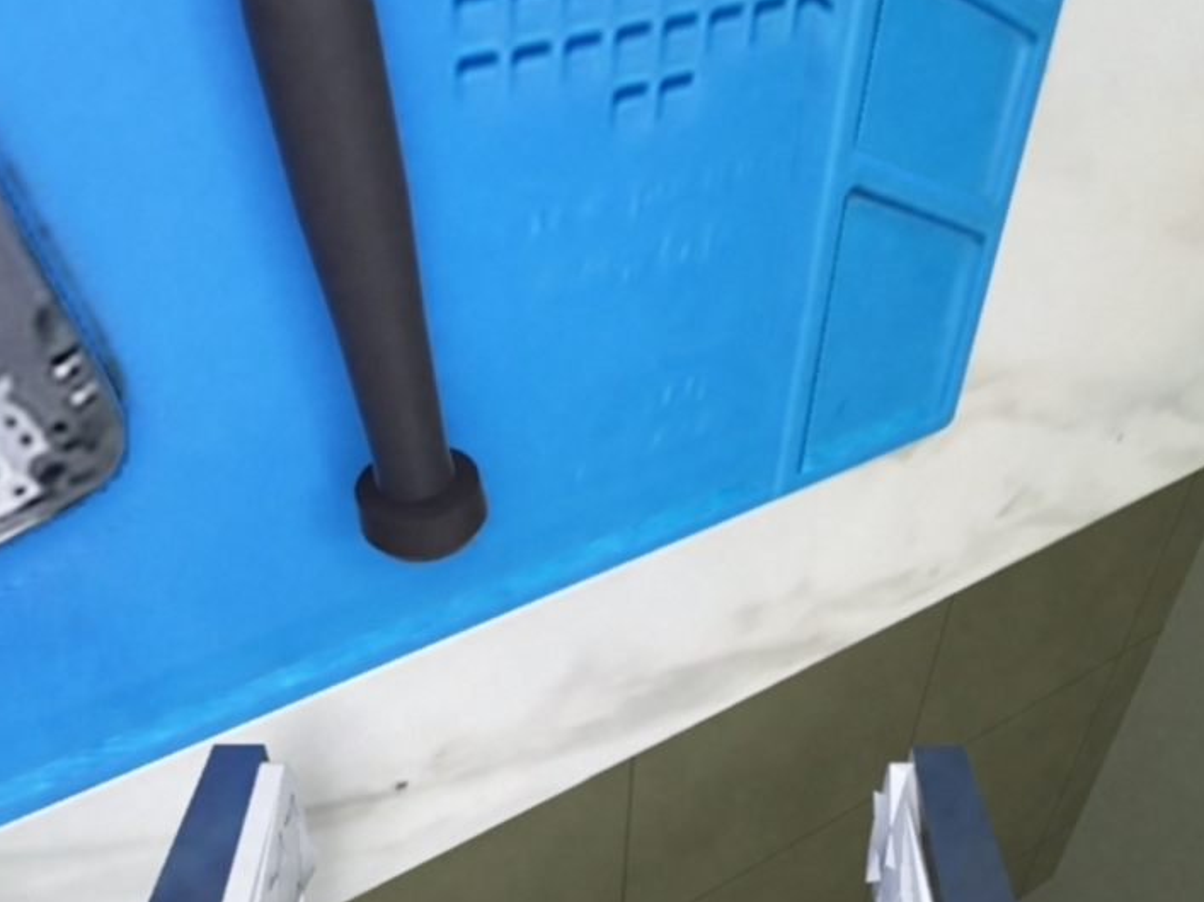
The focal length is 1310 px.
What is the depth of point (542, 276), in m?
0.19
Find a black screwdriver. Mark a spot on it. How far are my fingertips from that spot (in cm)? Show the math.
Where the fingertips would meet: at (590, 812), depth ~ 11.7 cm
Black screwdriver: at (297, 29), depth ~ 13.5 cm
Ahead = object depth - fingertip depth = 13.5 - 11.7 = 1.8 cm
Right of the fingertips ~ -3.1 cm
Down from the fingertips ~ -7.9 cm
Straight-line distance = sqrt(ahead**2 + right**2 + down**2) = sqrt(1.8**2 + (-3.1)**2 + (-7.9)**2) = 8.7 cm
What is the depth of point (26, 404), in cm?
14.6
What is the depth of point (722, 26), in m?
0.18
